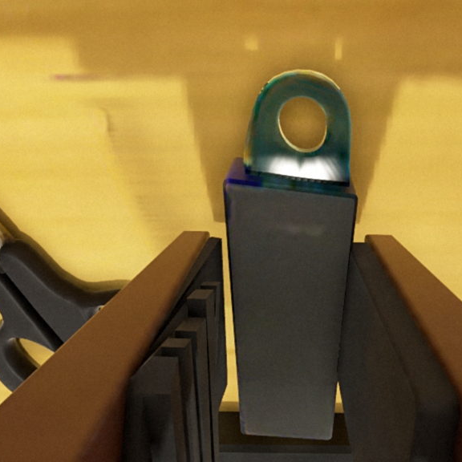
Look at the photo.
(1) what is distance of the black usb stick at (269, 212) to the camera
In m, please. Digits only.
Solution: 0.056
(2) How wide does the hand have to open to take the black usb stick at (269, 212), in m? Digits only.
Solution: 0.018
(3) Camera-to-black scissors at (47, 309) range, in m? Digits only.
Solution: 0.101
